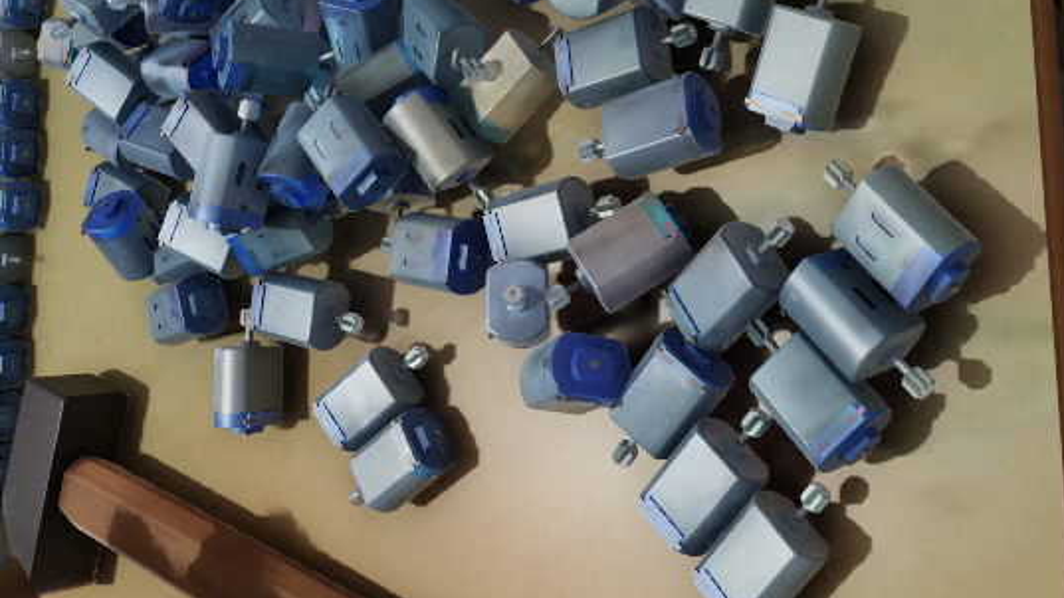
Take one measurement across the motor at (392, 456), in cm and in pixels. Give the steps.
Actual size ≈ 1.9 cm
Endpoints: (375, 435), (419, 491)
Apparent size = √((419 - 375)² + (491 - 435)²) = 71 px
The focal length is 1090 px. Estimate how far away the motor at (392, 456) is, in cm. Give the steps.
Depth = focal length · actual size / apparent size = 1090 · 1.9 / 71 = 29.2 cm
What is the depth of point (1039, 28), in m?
0.225
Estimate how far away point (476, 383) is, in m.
0.297
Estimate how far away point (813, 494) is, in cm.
22.9
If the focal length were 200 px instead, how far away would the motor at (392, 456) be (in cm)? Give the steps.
Depth = focal length · actual size / apparent size = 200 · 1.9 / 71 = 5.4 cm
